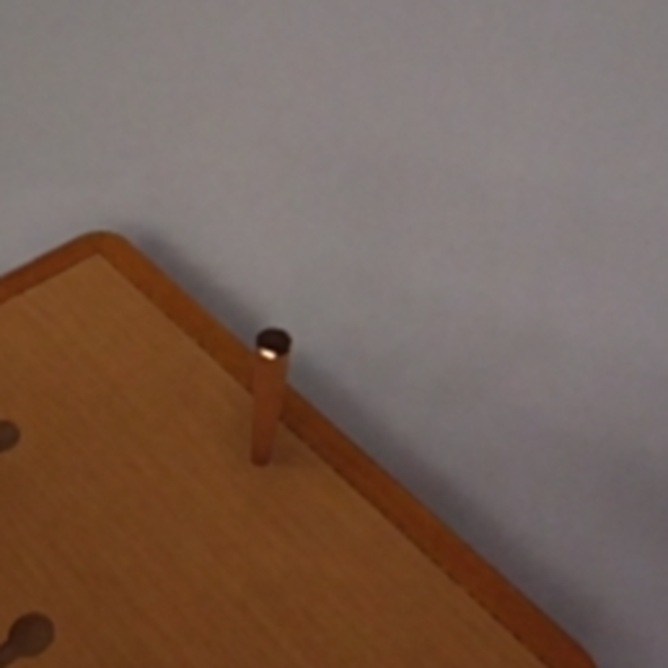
So how far away from us is the spot at (501, 247) in this picture?
Answer: 8.0in.
Does the spot at (454, 187) appear deeper in the image than the spot at (330, 643)?
Answer: yes
What is the distance between the camera and the spot at (565, 565)?
Answer: It's about 7.5in away.
the depth at the spot at (128, 394)?
Answer: That's 7.8in.
So how far away from us is the spot at (490, 50) in this picture?
Answer: Depth: 8.2in.
Estimate the distance from the camera to the spot at (405, 27).
Answer: Its depth is about 8.6in.
